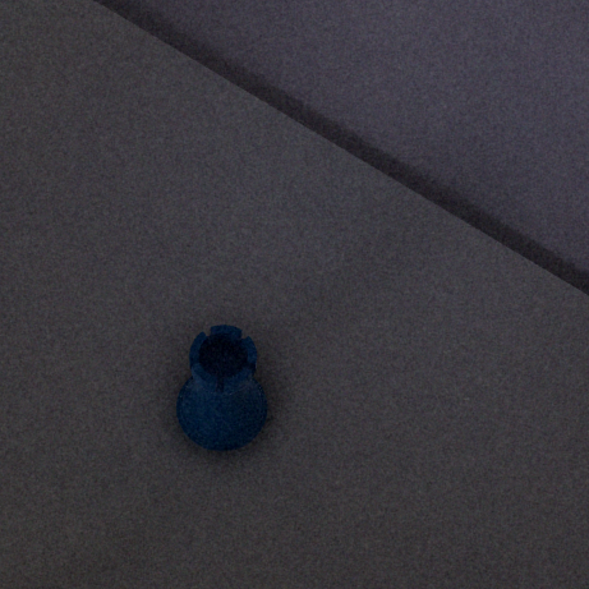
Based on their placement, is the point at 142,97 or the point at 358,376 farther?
the point at 142,97

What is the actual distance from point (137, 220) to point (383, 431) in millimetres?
65

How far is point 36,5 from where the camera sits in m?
0.426

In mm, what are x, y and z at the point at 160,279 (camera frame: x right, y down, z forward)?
(-26, -3, 399)

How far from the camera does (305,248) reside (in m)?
0.403

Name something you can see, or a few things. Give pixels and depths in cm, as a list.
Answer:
- blue rook [237, 409]: 37.6 cm

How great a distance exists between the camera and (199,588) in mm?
370

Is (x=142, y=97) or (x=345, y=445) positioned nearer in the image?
(x=345, y=445)

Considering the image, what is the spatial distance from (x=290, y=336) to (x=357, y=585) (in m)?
0.052

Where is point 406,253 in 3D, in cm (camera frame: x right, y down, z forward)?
(2.2, -0.8, 40.3)

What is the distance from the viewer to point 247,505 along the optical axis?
37.8 cm

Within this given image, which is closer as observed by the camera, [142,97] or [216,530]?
[216,530]

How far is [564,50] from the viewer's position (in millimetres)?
352

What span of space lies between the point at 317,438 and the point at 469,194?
0.061 metres

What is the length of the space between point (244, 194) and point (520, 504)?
0.083 meters

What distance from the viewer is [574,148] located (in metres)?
0.374

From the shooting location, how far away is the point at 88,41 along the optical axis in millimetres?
423

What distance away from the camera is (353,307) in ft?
1.305
